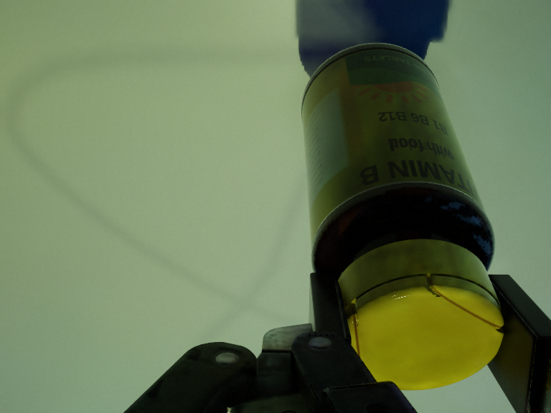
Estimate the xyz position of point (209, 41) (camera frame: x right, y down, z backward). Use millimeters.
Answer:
(-26, -65, -249)

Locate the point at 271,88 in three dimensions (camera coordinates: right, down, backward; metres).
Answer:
(-0.002, -0.049, -0.262)

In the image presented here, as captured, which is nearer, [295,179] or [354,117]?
[354,117]

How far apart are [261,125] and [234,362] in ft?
0.56

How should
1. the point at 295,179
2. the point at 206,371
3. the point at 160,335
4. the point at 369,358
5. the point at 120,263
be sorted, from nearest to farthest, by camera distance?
the point at 206,371 → the point at 369,358 → the point at 295,179 → the point at 120,263 → the point at 160,335

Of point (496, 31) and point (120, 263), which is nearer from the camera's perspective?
point (496, 31)

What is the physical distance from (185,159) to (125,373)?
178 mm

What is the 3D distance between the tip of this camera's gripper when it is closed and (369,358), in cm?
2.3

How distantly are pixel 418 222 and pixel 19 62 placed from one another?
18.5 cm

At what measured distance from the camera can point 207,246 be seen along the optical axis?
323mm

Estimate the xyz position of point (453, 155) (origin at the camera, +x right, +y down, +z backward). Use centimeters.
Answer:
(4.9, -1.4, -17.3)

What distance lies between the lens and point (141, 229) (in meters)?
0.32

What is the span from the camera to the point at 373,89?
190 mm

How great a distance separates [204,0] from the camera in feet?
0.78

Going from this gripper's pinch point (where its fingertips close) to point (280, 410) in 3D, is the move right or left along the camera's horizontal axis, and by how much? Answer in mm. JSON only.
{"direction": "left", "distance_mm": 34}

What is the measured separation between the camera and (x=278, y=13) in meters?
0.24

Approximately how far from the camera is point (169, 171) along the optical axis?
0.29 metres

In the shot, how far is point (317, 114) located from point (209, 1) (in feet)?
0.24

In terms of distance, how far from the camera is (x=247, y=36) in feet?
0.81

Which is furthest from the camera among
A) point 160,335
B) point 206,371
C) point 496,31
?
point 160,335

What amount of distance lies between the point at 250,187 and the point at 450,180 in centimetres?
14.6

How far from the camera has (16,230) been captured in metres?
0.32

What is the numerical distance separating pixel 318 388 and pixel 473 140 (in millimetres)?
195

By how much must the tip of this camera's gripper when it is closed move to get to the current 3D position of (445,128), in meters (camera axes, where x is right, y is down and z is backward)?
(0.015, -0.050, -0.015)

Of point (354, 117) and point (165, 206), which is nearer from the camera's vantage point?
point (354, 117)

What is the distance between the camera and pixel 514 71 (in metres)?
0.25

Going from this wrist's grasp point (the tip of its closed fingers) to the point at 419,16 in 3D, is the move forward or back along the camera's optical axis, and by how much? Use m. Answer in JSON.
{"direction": "forward", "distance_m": 0.070}
